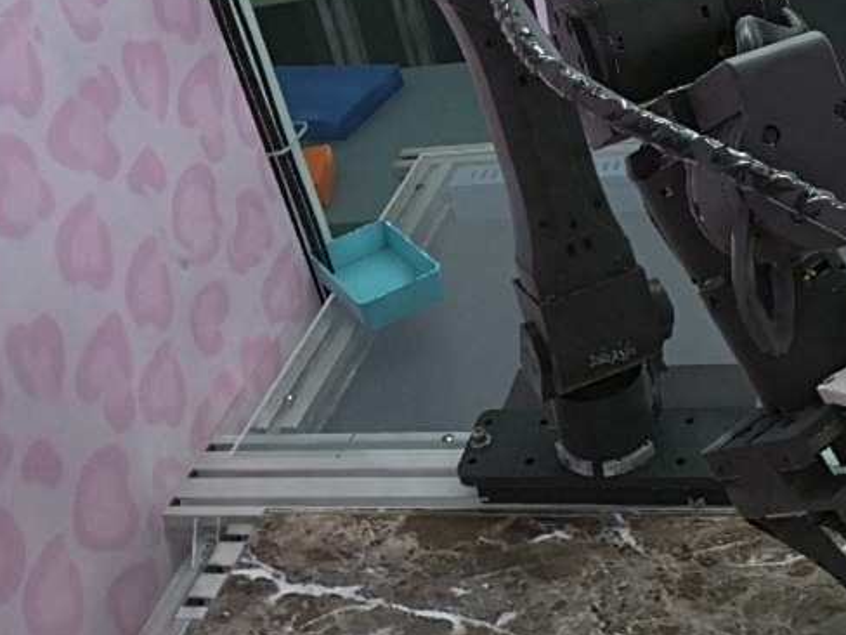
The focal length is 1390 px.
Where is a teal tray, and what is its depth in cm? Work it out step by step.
Pixel: (394, 262)
Endpoints: (333, 294), (424, 252)
Size in pixels = sqrt((424 - 333)^2 + (294 - 252)^2) = 100 px
Physical size ≈ 8.6 cm
Distance = focal length * physical size / size in pixels = 1390 * 8.6 / 100 = 119.5 cm
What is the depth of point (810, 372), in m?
0.518
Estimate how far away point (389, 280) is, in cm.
118.3
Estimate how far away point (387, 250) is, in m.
1.226
